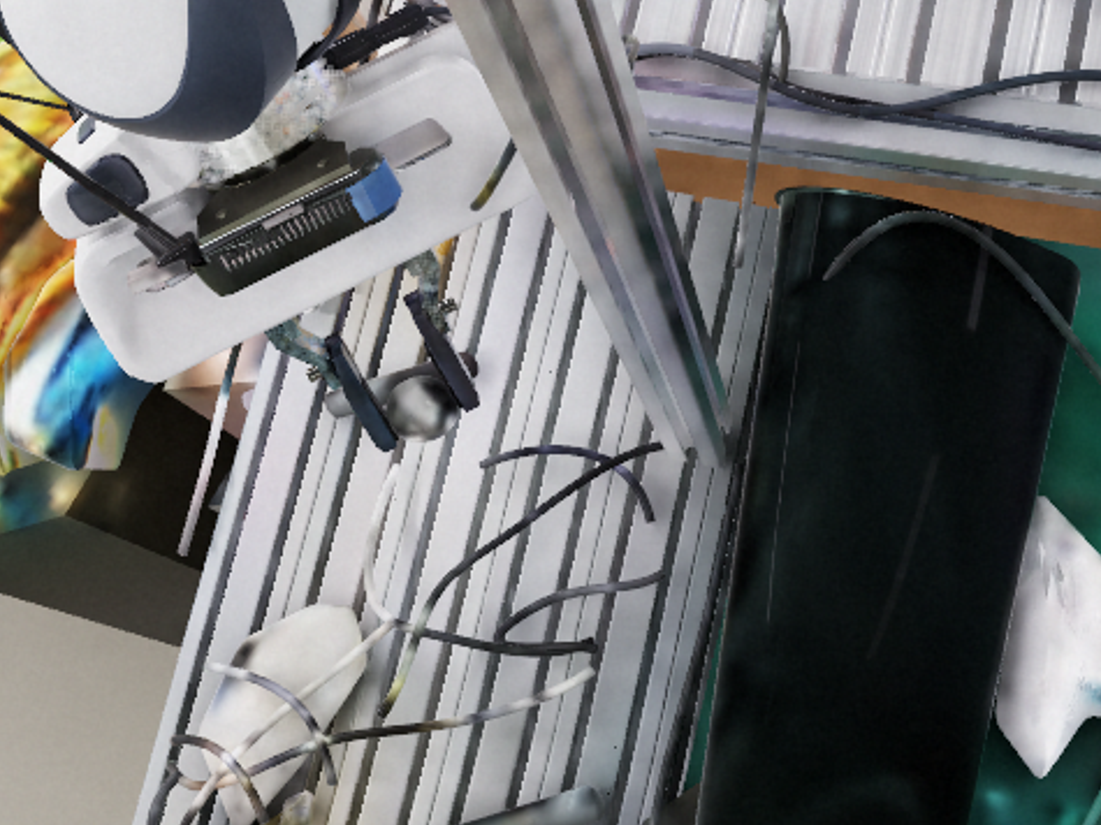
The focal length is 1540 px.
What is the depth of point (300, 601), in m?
0.836
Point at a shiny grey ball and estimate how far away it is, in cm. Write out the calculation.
Location: (411, 409)
Opposite edges: (389, 425), (451, 394)
Apparent size = √((451 - 389)² + (425 - 394)²) = 69 px
Real size ≈ 3.3 cm
Distance = focal length × real size / apparent size = 1540 × 3.3 / 69 = 73.7 cm
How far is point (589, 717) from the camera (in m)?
0.794
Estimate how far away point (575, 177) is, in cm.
49.0
